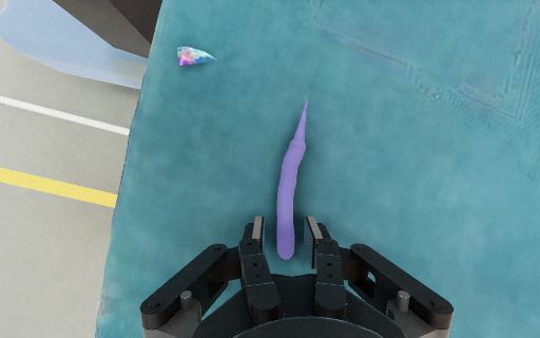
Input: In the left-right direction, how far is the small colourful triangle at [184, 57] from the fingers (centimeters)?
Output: Left by 7.9 centimeters
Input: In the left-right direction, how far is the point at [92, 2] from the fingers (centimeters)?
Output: Left by 27.0 centimeters
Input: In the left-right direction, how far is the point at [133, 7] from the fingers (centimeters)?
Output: Left by 22.4 centimeters
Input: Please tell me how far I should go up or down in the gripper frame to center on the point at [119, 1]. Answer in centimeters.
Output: Up by 23.3 centimeters
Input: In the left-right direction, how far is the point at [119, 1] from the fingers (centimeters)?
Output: Left by 22.7 centimeters
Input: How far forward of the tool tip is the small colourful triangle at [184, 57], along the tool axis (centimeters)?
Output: Around 4.2 centimeters
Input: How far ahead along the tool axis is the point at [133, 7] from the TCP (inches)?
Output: Around 11.2 inches
